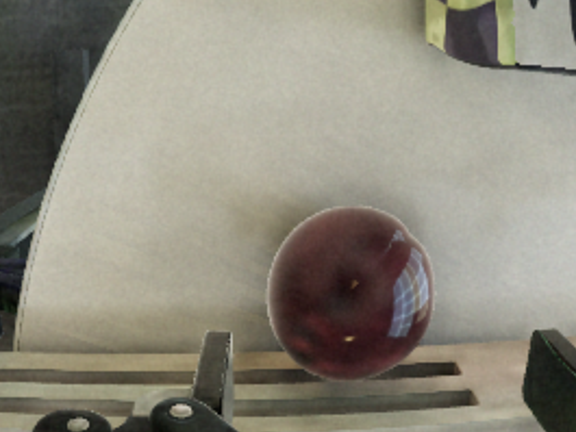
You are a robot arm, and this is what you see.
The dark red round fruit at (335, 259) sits 17.8 centimetres from the camera.
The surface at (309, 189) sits 21.7 centimetres from the camera.
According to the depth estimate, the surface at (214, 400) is 12.0 centimetres from the camera.
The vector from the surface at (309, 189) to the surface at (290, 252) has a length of 3.6 centimetres.
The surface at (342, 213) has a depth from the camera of 19.1 centimetres.
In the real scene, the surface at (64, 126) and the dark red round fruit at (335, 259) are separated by 108.3 centimetres, point to point.
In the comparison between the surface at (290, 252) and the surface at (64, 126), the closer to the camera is the surface at (290, 252).
